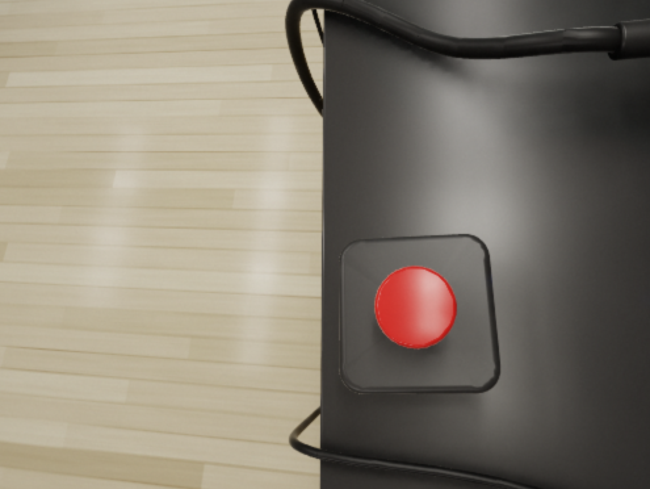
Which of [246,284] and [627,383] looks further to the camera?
[246,284]

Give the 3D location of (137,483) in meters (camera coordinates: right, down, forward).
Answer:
(-0.442, 0.565, 1.079)

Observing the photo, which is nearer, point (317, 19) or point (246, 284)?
point (317, 19)

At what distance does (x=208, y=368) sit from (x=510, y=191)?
98.1 cm

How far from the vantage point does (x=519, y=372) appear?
0.264 metres

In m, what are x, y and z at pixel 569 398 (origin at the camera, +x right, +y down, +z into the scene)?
(0.150, 0.095, 0.254)

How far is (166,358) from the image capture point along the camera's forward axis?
44.82 inches

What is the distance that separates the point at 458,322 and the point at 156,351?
3.497ft

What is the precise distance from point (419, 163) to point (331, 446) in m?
0.201

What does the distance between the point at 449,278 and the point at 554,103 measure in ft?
0.547

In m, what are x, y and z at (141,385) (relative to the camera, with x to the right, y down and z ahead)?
(-0.459, 0.354, 1.135)

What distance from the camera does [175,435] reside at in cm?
108.6

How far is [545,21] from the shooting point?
1.036 ft

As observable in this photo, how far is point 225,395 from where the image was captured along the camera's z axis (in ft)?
3.555

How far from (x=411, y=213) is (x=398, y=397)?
12.4cm

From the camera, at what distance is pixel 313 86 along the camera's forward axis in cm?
49.6

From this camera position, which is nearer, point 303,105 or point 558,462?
point 558,462

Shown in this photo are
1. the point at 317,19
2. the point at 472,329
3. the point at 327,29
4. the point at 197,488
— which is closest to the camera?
the point at 472,329

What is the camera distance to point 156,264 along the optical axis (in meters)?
1.207

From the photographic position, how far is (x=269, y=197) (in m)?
1.185

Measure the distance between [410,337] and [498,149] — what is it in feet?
0.550

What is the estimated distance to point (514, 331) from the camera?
10.62 inches

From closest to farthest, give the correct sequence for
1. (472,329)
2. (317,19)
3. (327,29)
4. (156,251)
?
(472,329) → (327,29) → (317,19) → (156,251)
